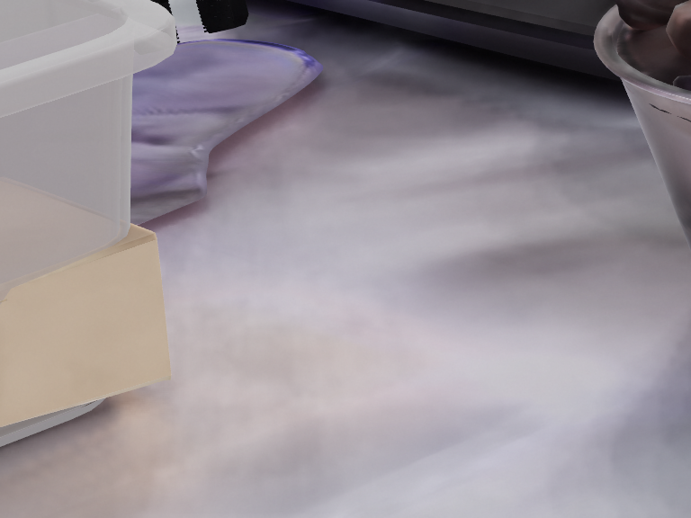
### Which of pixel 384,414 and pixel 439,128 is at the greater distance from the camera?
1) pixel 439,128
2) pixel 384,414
1)

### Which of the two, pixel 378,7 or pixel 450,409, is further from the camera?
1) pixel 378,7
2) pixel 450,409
1)

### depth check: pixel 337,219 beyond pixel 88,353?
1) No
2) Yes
2)

